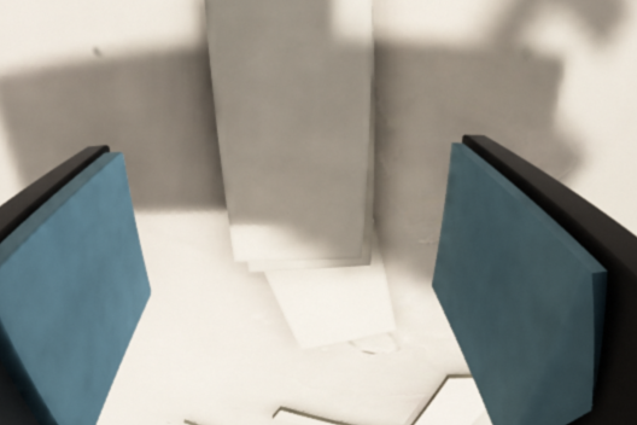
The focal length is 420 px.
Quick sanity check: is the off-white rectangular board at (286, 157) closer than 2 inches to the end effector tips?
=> yes
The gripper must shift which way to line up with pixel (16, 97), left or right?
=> To line up with pixel (16, 97), the gripper must shift left.
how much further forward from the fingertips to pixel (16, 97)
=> The approach-axis offset between the TCP and pixel (16, 97) is 1.5 inches.
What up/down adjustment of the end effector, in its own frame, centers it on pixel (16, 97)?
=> To bring the jaws onto pixel (16, 97) vertically in the wrist view, the gripper should travel 0.8 inches up.
